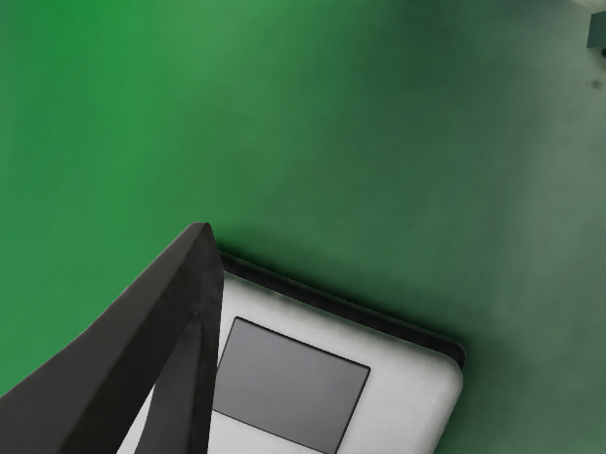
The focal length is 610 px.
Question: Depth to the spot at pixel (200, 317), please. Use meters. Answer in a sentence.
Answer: The depth of the spot at pixel (200, 317) is 0.096 m.

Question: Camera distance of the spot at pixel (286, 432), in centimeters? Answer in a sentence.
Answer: Along the camera's viewing axis, the spot at pixel (286, 432) is 84.3 cm out.

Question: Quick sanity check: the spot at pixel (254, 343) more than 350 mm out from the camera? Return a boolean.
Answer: true

